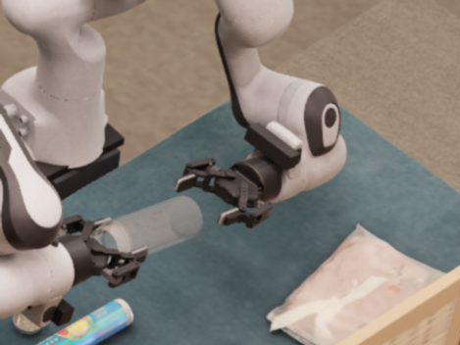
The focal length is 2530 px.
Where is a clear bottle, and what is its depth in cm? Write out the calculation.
Position in the image: (170, 213)
Opposite edges: (140, 209), (155, 251)
Span in the image = √((155 - 140)² + (251 - 209)²) = 45 px
True span ≈ 6.6 cm
Depth = focal length × true span / span in the image = 2530 × 6.6 / 45 = 371.1 cm
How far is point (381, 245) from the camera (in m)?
4.21
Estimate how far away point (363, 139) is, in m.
4.41
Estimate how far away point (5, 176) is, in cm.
342.4
